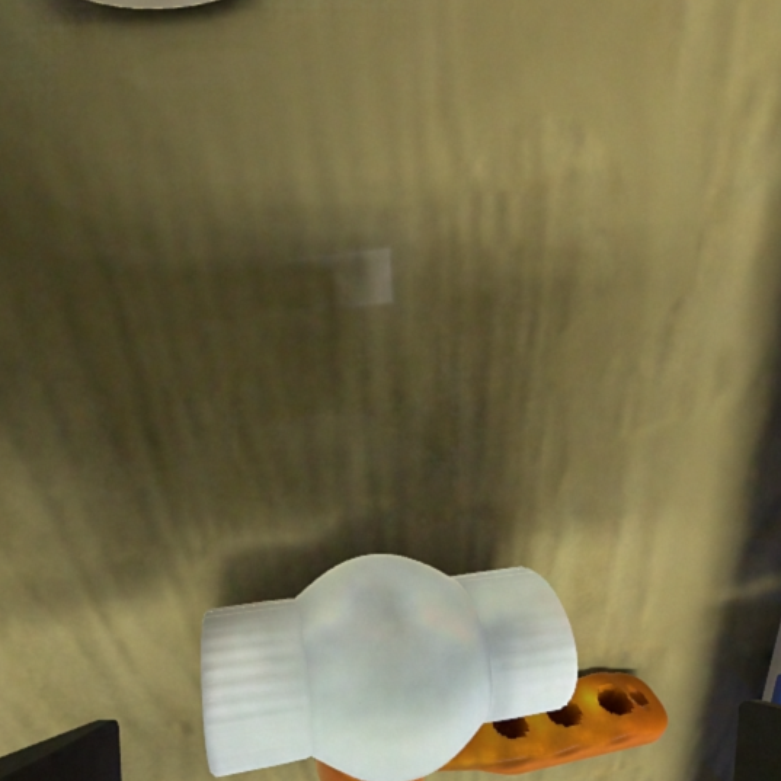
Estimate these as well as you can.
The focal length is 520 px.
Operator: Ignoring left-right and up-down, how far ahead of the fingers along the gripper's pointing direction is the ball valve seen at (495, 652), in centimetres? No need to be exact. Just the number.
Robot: 2
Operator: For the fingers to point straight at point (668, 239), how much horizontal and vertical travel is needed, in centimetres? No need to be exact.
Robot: right 5 and up 8
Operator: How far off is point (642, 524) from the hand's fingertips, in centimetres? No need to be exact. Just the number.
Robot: 9
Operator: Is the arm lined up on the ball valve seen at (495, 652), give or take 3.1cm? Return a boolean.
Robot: True
